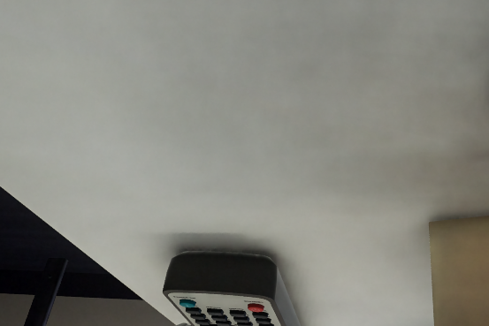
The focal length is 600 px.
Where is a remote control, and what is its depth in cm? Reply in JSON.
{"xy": [233, 293], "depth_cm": 25.1}
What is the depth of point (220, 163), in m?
0.202
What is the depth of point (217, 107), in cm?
17.4
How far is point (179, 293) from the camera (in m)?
0.257
